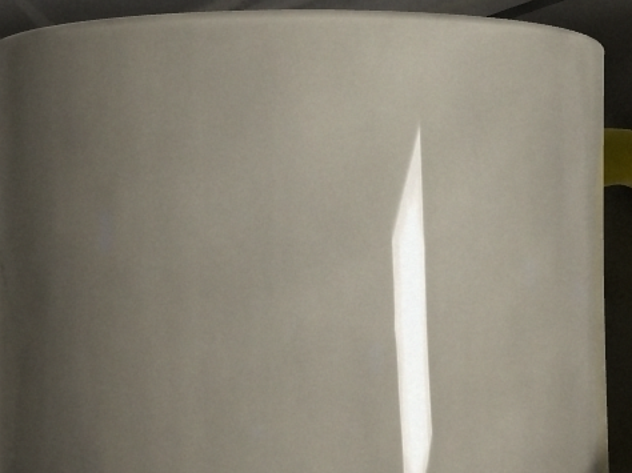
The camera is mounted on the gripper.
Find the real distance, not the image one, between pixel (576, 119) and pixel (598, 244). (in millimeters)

17 mm.

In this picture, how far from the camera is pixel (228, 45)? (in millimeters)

121 mm.

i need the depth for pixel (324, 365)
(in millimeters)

122 mm.

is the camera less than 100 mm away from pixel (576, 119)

No.

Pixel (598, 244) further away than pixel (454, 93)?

Yes.

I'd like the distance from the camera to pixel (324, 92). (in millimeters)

121 mm.

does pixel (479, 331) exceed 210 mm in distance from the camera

No.

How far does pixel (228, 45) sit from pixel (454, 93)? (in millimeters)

24 mm.

